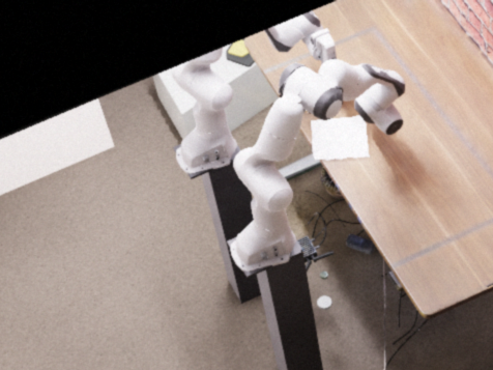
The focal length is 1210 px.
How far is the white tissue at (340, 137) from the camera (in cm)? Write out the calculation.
Real span ≈ 19.6 cm
Edge pixels: (311, 141), (366, 135)
Span in the image = √((366 − 311)² + (141 − 135)²) = 55 px
Depth = focal length × real span / span in the image = 1210 × 19.6 / 55 = 431.2 cm
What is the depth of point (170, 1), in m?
2.502
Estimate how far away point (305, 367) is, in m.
4.612
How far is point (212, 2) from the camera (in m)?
2.479
